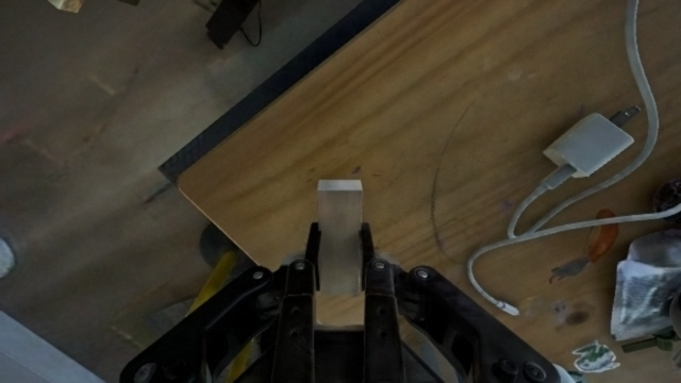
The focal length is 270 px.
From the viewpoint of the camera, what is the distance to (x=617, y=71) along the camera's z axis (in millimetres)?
169

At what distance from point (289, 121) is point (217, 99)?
1.03m

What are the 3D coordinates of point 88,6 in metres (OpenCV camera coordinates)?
(-0.859, -0.630, 0.924)

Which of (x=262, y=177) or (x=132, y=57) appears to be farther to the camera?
(x=132, y=57)

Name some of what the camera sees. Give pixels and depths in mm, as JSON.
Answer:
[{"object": "white charger cable", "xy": [653, 120], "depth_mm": 149}]

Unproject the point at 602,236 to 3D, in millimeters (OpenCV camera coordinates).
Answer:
(214, 37, 221)

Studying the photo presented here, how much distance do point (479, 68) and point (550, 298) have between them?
8.66 inches

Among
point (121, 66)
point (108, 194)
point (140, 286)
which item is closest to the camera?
point (121, 66)

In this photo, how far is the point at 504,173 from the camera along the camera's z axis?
0.643 ft

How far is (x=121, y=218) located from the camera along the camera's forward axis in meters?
1.27

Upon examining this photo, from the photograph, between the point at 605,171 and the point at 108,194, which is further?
the point at 108,194

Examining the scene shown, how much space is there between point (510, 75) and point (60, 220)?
5.936 feet

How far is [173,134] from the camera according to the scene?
43.70 inches

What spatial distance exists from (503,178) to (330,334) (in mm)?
170

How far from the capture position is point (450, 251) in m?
0.22

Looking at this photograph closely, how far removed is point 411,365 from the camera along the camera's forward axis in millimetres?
86

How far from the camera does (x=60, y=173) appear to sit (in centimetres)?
117.3

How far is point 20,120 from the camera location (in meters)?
1.08
